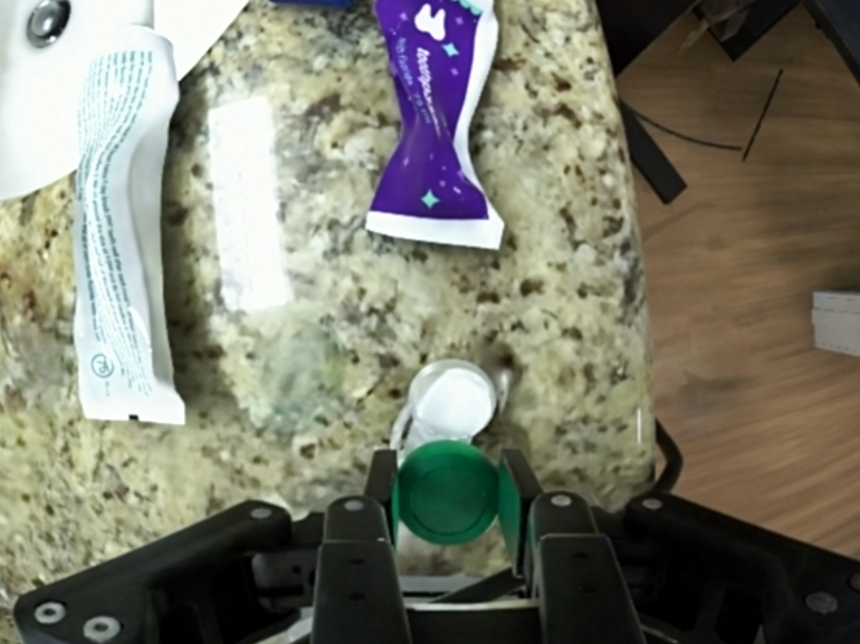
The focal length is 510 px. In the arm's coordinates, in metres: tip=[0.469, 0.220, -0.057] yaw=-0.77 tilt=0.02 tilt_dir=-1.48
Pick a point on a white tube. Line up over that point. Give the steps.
White tube: pixel (129, 376)
Spot straight below the gripper: (441, 435)
Error right in the image ≈ -0.112 m
Error up in the image ≈ 0.024 m
Image right, in the arm's axes = (cos(yaw), sin(yaw)) = (cos(-0.77), sin(-0.77)) = (0.718, -0.696)
Image up, in the arm's axes = (-sin(yaw), cos(yaw)) = (0.696, 0.718)
Move = error right × image right + error up × image up = -0.112 × (0.718, -0.696) + 0.024 × (0.696, 0.718) = (-0.064, 0.095) m
Goal = tip + move = (0.469, 0.220) + (-0.064, 0.095) = (0.405, 0.315) m
Length of the move = √((-0.064)² + 0.095²) = 0.115 m
Lined up before moving (within 0.02 m)? 0.115 ≥ 0.02, so no
